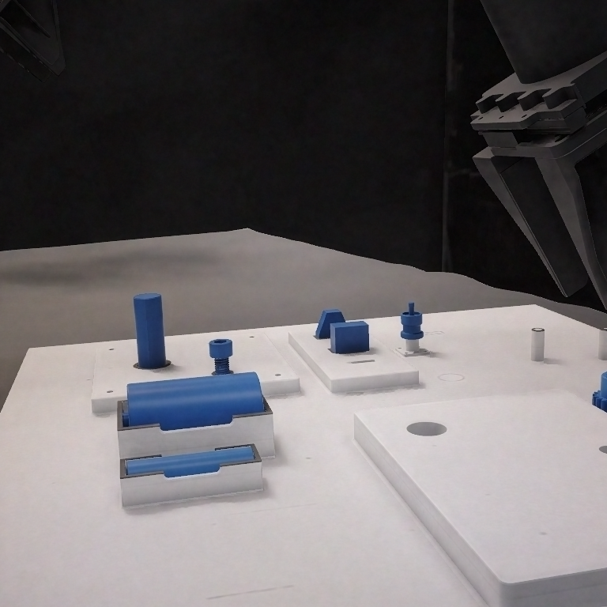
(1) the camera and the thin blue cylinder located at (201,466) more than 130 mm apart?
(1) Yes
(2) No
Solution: 1
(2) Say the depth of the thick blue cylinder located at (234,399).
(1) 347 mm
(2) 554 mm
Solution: 1
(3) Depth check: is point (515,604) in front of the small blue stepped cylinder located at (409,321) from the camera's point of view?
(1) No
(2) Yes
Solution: 2
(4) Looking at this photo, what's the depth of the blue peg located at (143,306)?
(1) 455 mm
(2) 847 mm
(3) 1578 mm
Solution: 1
